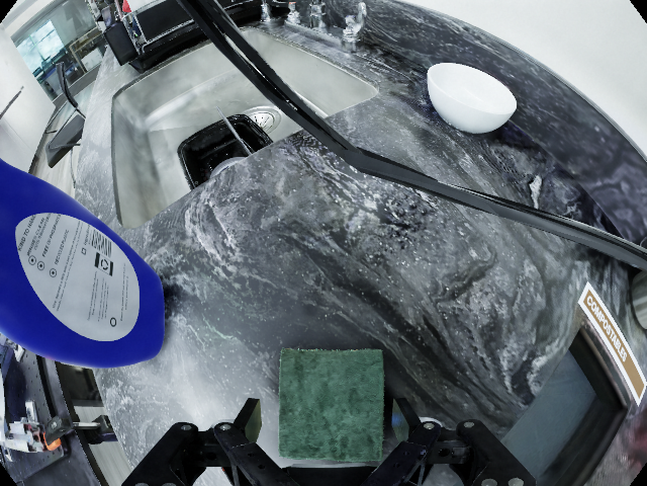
The black dish rack at (177, 38) is how far from the camera? A rough figure will do. Tell me briefly.
The camera is 0.46 metres from the black dish rack at (177, 38).

Depth check: which is nearer the camera, the office chair at (49, 144) or the white bowl at (482, 102)? Tell me briefly.
The white bowl is the nearer one.

Distance of the point at (440, 41) from the lens? A rough figure will do. Tell me briefly.
Depth: 0.30 metres.

Work out which of the cutlery caddy at (116, 42) and the point at (431, 172) is closer to the camera. Tell me briefly.
The point at (431, 172) is closer.

